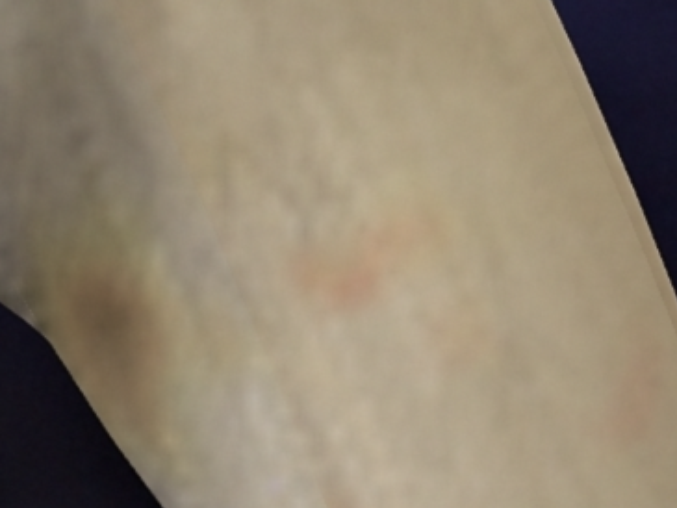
Q1. Determine the distance from pixel <399, 505> to pixel <45, 41>. (Unit: cm) No need to be exact.
A1. 5 centimetres

Q2. How far away from the viewer does pixel <93, 382> sit in cm? No need to be exact.
A2. 30 centimetres

Q3. Is pixel <193, 336> out past 50 centimetres from the camera? Return a boolean.
A3. False

Q4. Camera-to-pixel <611, 23> range in cm? No need to be exact.
A4. 37 centimetres

